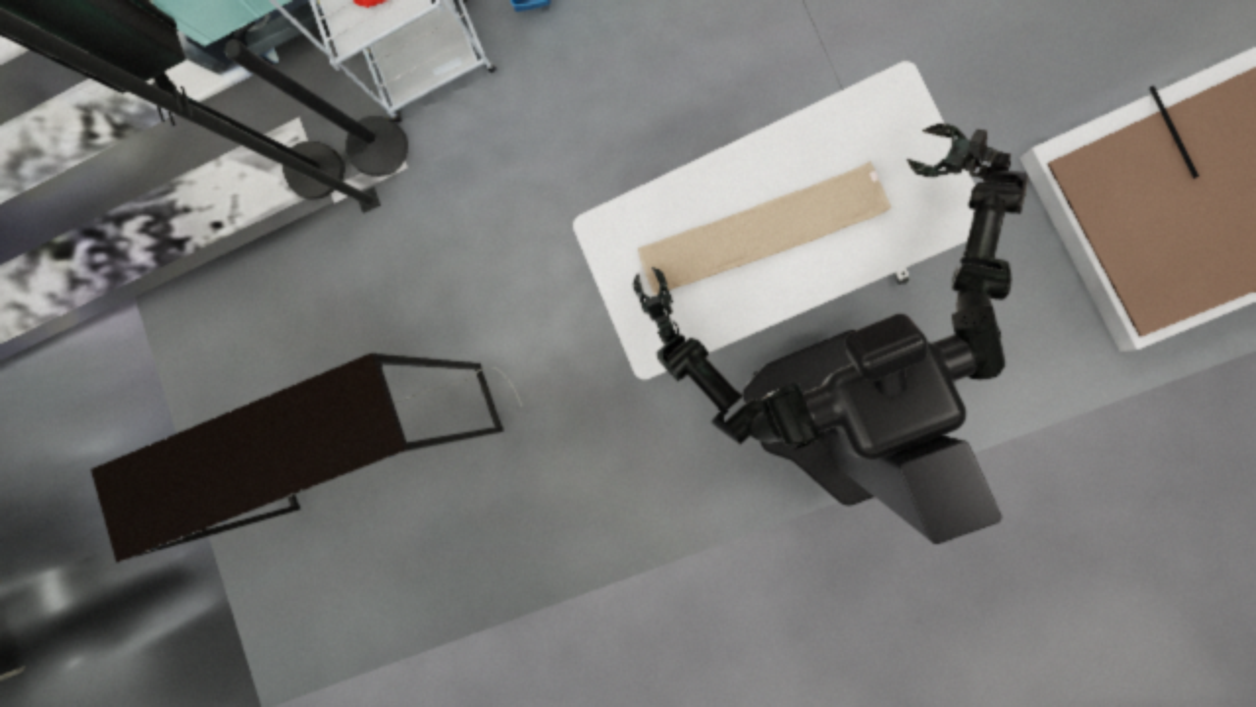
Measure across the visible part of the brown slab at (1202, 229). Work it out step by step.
Real size ≈ 77.2 cm
Endpoints: (1150, 114), (1235, 300)
Size in the image = √((1235 − 1150)² + (300 − 114)²) = 205 px
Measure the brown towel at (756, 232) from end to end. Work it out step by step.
Real size ≈ 78.4 cm
Endpoints: (645, 274), (882, 185)
Size in the image = √((882 − 645)² + (274 − 185)²) = 253 px
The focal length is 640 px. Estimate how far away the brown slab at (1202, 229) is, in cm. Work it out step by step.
Distance from the camera = focal length × real size / size in the image = 640 × 77.2 / 205 = 241.0 cm
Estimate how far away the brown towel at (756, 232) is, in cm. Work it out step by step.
Distance from the camera = focal length × real size / size in the image = 640 × 78.4 / 253 = 198.3 cm
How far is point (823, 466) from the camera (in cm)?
245.5
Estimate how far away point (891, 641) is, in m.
2.672
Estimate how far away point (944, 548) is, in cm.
265.7
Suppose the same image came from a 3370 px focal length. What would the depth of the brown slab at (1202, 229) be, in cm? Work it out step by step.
Distance from the camera = focal length × real size / size in the image = 3370 × 77.2 / 205 = 1269.1 cm
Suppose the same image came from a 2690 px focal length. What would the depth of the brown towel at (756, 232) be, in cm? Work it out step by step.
Distance from the camera = focal length × real size / size in the image = 2690 × 78.4 / 253 = 833.6 cm
